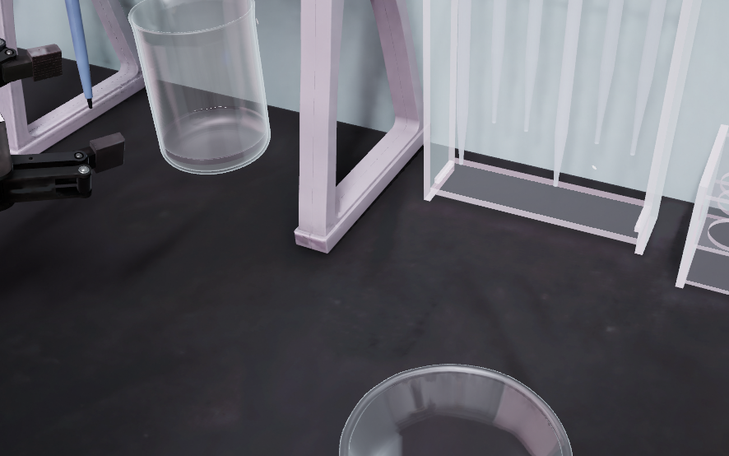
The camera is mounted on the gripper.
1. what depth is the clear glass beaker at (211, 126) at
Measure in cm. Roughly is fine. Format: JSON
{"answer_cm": 59}
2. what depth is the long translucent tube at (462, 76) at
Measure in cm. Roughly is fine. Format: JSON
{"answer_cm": 53}
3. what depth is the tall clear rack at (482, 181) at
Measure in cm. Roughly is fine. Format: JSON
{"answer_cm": 57}
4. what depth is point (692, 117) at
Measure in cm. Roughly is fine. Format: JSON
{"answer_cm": 53}
